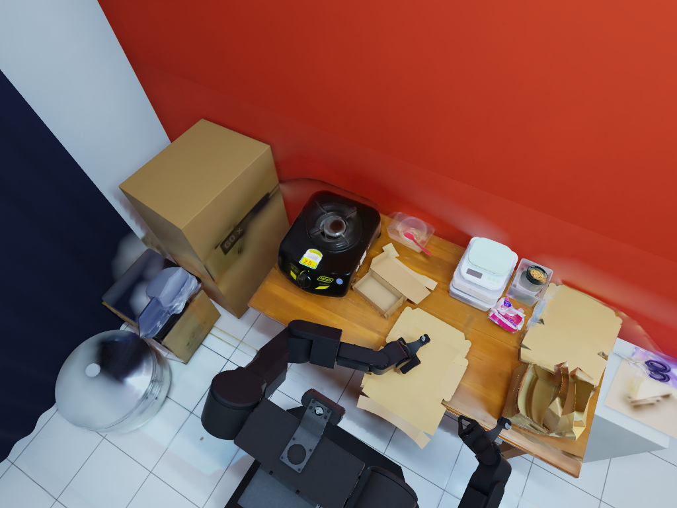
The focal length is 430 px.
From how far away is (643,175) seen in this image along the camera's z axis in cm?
110.7

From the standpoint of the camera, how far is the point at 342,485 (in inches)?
34.35

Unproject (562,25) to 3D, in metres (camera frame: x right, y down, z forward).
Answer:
(0.477, -0.487, 0.925)

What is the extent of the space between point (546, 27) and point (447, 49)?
23.6 cm

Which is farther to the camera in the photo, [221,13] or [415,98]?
[221,13]

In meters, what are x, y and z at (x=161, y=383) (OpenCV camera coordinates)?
(-0.879, 0.643, 2.156)

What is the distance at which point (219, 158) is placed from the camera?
1.800m

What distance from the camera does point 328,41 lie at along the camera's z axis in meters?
1.260

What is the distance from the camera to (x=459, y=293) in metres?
1.559

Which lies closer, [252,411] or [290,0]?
[252,411]

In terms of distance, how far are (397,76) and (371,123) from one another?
0.222 m

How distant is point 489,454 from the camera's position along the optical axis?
116.5cm

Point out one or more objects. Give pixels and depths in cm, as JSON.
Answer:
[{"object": "silver metal pot", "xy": [114, 365], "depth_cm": 202.3}, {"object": "folded cardboard box", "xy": [539, 389], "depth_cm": 137.0}, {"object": "black gas stove", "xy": [303, 273], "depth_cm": 159.7}, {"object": "brown cardboard box", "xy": [391, 299], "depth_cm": 162.8}]

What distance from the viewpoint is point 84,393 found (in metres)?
1.969

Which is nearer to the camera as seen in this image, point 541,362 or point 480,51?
point 480,51

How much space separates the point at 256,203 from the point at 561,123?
1.281 m

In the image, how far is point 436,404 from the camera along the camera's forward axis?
4.662 feet

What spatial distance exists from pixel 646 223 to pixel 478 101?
1.922 ft
